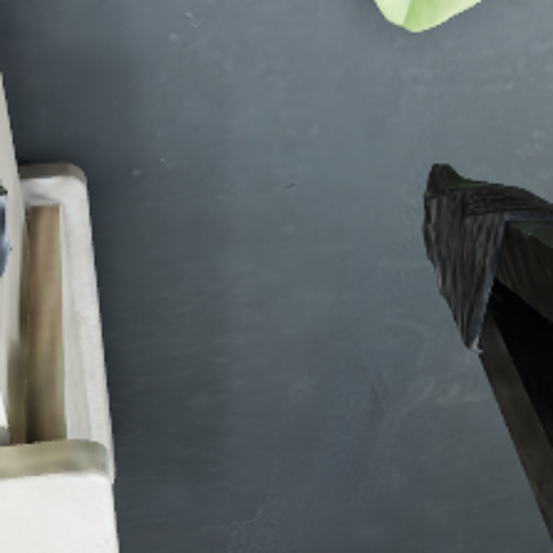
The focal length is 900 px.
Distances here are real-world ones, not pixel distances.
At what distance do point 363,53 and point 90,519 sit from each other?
147 millimetres

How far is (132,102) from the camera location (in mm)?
253

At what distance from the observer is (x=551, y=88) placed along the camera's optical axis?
28.1cm

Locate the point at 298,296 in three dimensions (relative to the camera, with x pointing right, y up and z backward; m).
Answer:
(0.007, -0.006, -0.319)

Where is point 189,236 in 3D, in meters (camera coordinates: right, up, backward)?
(-0.028, 0.013, -0.291)

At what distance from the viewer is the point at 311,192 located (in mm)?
289

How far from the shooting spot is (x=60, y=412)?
205 mm

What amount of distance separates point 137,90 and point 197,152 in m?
0.03

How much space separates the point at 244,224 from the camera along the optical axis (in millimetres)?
292

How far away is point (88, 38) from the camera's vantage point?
0.24 meters

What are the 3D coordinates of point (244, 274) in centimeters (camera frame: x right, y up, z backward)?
(-1.1, 0.1, -30.7)

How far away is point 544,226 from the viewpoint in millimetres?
122

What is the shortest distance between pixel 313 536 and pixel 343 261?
0.16 metres

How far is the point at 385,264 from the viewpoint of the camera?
1.040 ft

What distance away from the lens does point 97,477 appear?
185mm

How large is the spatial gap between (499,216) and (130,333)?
208mm
